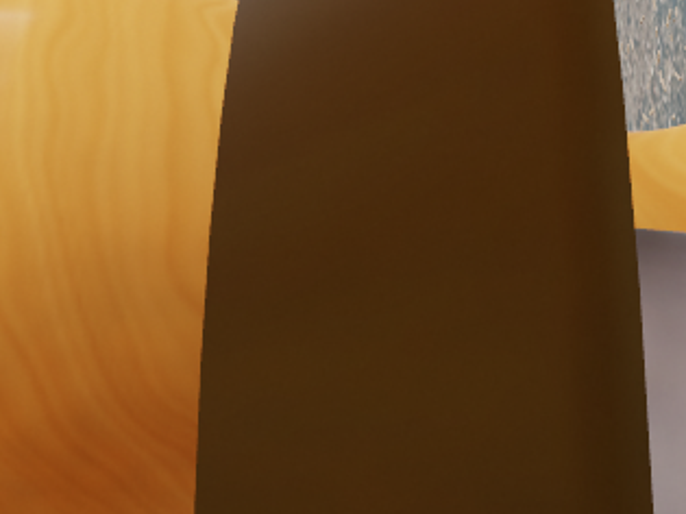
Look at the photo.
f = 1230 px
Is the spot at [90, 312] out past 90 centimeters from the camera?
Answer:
No
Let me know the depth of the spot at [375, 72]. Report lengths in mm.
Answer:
72 millimeters
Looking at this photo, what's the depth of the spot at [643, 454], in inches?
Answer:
2.2 inches
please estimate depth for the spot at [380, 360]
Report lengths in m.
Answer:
0.065 meters
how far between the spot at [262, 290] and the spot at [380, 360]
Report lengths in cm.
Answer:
1.1 centimeters
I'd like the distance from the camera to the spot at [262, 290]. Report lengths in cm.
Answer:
7.2 centimeters
